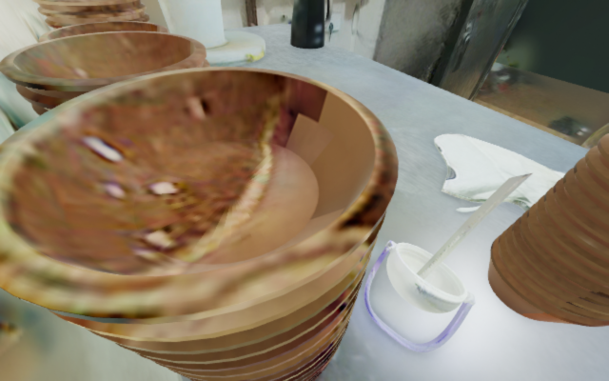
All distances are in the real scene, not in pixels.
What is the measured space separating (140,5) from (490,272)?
57.3 centimetres

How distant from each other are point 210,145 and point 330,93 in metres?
0.062

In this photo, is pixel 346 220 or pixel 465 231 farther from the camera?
pixel 465 231

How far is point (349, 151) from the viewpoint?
0.308ft

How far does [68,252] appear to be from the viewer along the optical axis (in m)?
0.055

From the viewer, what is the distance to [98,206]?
79 mm

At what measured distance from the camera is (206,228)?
8.5cm

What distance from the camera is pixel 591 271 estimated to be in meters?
0.189

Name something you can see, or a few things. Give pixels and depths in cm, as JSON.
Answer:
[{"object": "stacked brown bowls", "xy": [96, 212], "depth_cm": 7.6}]

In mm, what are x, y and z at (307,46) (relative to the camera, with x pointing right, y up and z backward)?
(14, 594, -981)

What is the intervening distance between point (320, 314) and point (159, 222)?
64 millimetres

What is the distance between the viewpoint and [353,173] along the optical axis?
0.284 feet

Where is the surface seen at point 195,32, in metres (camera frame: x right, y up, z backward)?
(-0.361, 0.522, -0.790)

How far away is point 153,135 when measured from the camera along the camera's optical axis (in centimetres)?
10.6

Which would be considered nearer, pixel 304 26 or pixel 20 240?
pixel 20 240

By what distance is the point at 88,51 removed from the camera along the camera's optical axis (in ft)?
0.630

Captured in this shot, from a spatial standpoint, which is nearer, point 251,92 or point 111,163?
point 111,163

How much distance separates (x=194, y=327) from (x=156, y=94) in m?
0.101
